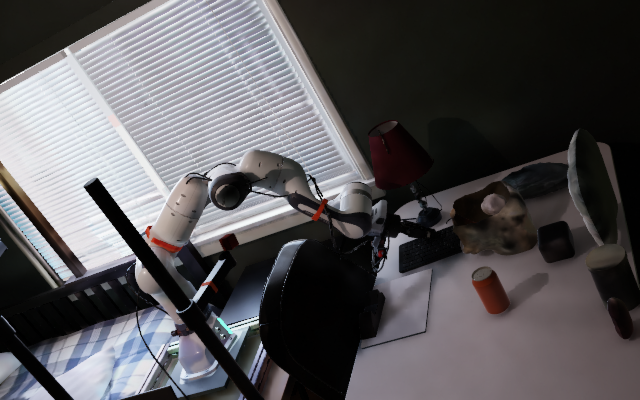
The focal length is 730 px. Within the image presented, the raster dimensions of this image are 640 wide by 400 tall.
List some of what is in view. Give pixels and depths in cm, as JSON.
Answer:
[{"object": "small black cube", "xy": [550, 237], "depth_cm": 192.2}, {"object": "brown hollow container", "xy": [498, 205], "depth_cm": 208.9}, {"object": "thin curved panel", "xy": [585, 169], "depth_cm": 175.7}]

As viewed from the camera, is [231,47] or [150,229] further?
[231,47]

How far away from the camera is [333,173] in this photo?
2691mm

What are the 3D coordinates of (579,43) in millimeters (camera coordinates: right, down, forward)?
(795, -480, 2242)

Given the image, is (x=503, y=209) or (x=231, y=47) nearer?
(x=503, y=209)

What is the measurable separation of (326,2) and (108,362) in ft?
5.15

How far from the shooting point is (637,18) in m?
2.17

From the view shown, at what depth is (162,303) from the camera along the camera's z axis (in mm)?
2192

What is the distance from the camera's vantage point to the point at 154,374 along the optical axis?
236.4 centimetres

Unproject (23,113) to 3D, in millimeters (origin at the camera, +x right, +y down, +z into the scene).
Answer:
(-1156, -337, 2851)

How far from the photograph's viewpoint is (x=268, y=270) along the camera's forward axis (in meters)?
2.90

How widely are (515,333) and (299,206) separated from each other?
2.309 ft

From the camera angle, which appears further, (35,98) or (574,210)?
(35,98)

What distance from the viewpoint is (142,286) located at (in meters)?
2.08

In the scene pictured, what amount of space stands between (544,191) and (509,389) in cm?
77.4

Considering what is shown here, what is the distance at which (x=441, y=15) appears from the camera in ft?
7.51

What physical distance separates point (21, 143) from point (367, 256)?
145.9 cm

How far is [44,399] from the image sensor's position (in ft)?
8.82
